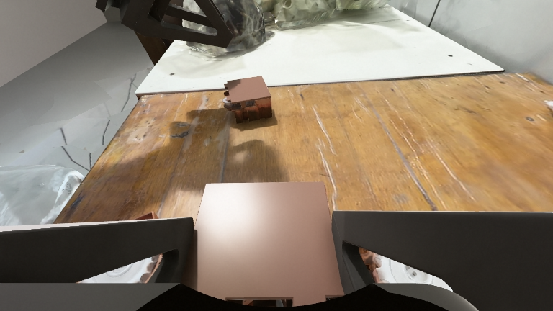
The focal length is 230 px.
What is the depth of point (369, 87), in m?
0.342
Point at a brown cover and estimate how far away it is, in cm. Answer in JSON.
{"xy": [271, 254], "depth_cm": 8.5}
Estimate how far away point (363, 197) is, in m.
0.203
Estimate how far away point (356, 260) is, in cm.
7.5
